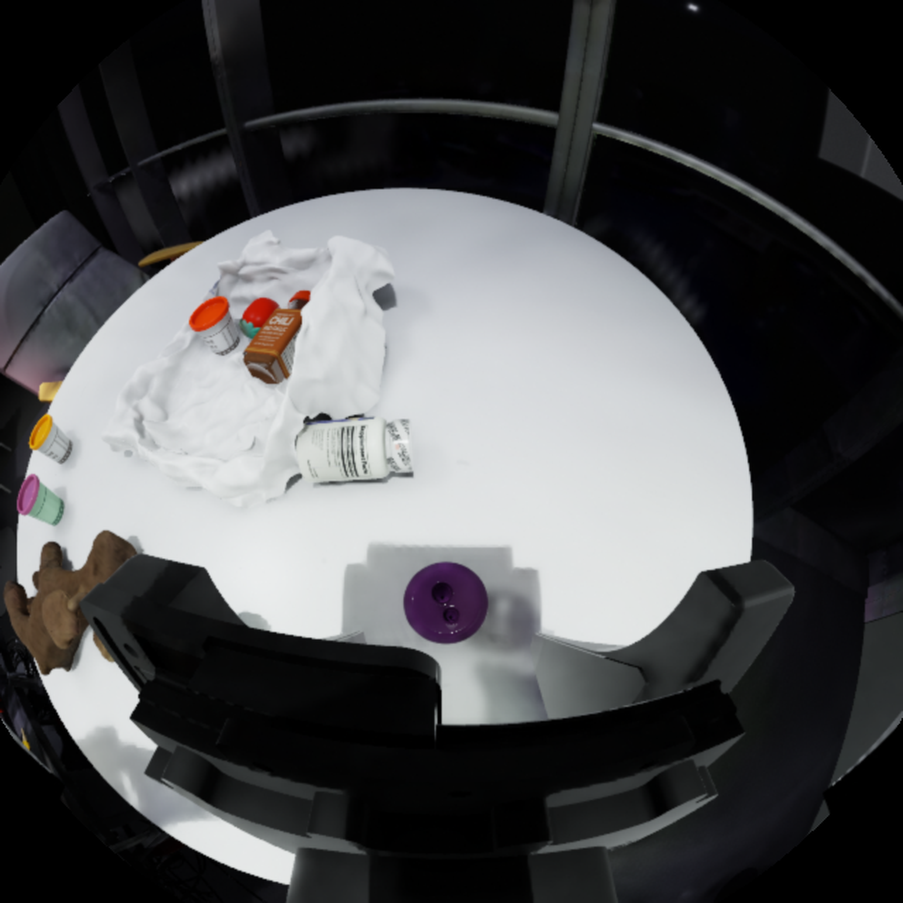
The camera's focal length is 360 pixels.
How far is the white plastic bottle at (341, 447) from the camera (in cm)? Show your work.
Physical span ≈ 4.5 cm
Opposite edges: (340, 419), (343, 481)
Span in the image = √((343 − 340)² + (481 − 419)²) = 62 px
Depth = focal length × physical span / span in the image = 360 × 4.5 / 62 = 26.1 cm
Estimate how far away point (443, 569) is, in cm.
18.5
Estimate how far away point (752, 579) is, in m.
0.04
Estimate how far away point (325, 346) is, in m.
0.27
